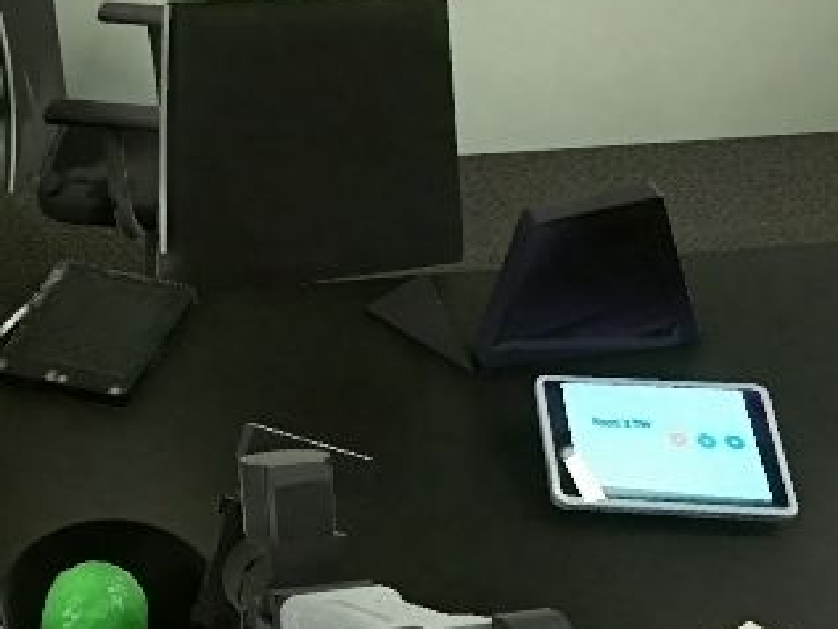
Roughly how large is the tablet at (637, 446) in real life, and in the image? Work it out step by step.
Actual span ≈ 26.9 cm
Edges: (542, 442), (782, 453)
Span in pixels = √((782 - 542)² + (453 - 442)²) = 240 px
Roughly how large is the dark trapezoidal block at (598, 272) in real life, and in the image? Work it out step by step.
Actual span ≈ 23.8 cm
Edges: (494, 287), (678, 261)
Span in pixels = √((678 - 494)² + (287 - 261)²) = 186 px
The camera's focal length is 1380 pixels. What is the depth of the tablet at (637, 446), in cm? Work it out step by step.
Distance = focal length · actual span / span in pixels = 1380 · 26.9 / 240 = 154.7 cm
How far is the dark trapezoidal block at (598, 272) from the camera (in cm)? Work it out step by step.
Distance = focal length · actual span / span in pixels = 1380 · 23.8 / 186 = 176.6 cm
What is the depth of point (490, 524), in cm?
147.3
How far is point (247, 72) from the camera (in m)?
2.005
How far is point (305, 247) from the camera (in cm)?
211.8
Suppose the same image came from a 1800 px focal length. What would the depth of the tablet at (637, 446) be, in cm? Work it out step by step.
Distance = focal length · actual span / span in pixels = 1800 · 26.9 / 240 = 201.8 cm
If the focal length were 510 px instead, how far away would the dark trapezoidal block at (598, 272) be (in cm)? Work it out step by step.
Distance = focal length · actual span / span in pixels = 510 · 23.8 / 186 = 65.3 cm
